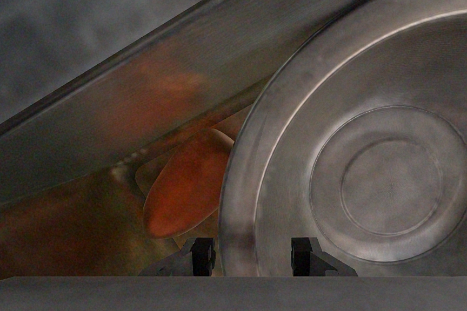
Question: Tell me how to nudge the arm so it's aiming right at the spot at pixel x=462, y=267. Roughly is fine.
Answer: 0.20m to the right, 0.07m down.

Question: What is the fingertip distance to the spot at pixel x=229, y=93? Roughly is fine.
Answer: Around 0.12m.

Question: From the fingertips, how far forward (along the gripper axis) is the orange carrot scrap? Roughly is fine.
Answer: Around 0.06m.

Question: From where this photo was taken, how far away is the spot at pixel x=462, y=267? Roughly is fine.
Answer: Around 0.25m.

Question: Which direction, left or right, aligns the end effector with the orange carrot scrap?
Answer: Left.

